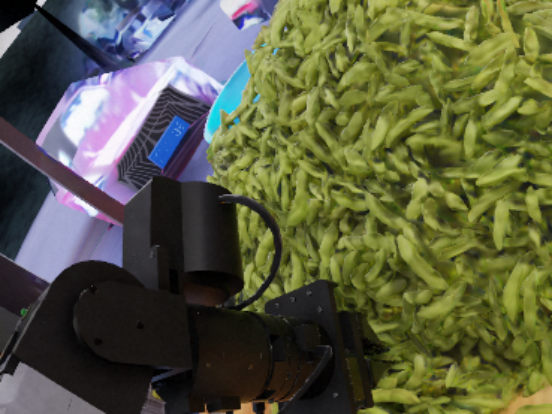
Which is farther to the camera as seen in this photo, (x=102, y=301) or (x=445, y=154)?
(x=445, y=154)

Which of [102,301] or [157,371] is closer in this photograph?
[102,301]

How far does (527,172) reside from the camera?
336 mm

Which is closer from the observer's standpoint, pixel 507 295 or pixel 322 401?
pixel 322 401

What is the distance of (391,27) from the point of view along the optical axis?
1.361ft

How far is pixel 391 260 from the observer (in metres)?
0.377

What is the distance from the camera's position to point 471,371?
373mm

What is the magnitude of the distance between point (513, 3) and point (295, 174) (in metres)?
0.283

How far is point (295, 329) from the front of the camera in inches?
10.83

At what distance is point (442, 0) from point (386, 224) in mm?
227

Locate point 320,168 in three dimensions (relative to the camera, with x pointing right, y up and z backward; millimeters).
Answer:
(45, 39, -457)

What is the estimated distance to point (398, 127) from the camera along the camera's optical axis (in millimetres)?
372

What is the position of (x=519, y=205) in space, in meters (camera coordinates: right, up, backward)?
(0.193, -0.001, -0.329)

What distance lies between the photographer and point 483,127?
0.347 metres

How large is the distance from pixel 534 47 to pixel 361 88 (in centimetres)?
16.6

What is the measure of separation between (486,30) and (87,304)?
1.284 ft

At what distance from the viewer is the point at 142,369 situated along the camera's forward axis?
0.616 ft

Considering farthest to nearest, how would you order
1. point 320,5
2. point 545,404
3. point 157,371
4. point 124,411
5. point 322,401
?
point 320,5 → point 545,404 → point 322,401 → point 157,371 → point 124,411

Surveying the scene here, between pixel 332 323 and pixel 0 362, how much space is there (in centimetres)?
20.3

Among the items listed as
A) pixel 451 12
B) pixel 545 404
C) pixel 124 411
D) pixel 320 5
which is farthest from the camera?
pixel 320 5

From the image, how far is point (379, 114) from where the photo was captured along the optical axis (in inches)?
15.83

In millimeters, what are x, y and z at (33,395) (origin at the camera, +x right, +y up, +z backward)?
(-94, -70, -149)

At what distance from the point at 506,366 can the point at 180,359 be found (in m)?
0.305
